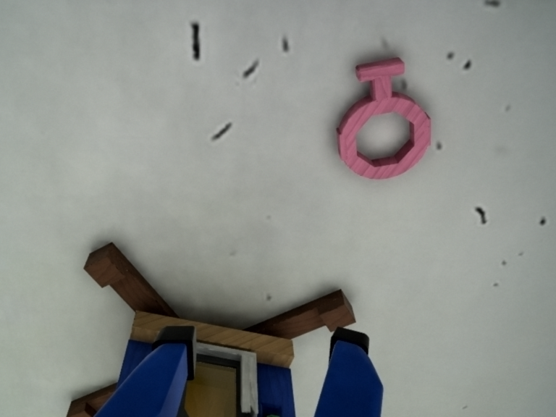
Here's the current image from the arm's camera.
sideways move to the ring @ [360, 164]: Right: 5.1 cm
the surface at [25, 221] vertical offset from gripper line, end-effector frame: Up: 1.1 cm
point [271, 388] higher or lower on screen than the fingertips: Lower
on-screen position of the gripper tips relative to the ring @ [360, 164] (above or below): Below
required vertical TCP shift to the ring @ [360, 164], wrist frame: Up: 4.3 cm
